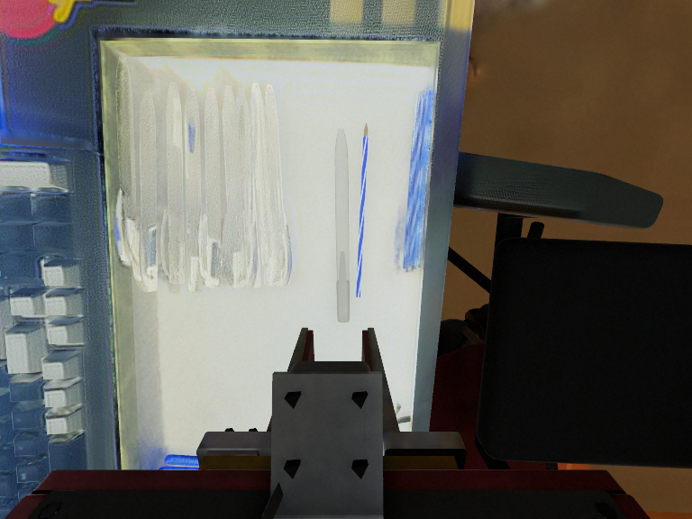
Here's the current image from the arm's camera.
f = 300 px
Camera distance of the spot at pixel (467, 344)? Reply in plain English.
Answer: From the viewpoint of this photo, the spot at pixel (467, 344) is 85.7 centimetres away.
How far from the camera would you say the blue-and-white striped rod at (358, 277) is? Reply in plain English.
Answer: The blue-and-white striped rod at (358, 277) lies at roughly 20.8 centimetres from the camera.
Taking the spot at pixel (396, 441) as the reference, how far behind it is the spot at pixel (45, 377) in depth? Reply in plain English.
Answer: Taking the spot at pixel (396, 441) as the reference, the spot at pixel (45, 377) is farther away by 9.8 centimetres.
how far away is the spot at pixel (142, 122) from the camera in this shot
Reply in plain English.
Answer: The picture puts the spot at pixel (142, 122) at a depth of 18.7 centimetres.
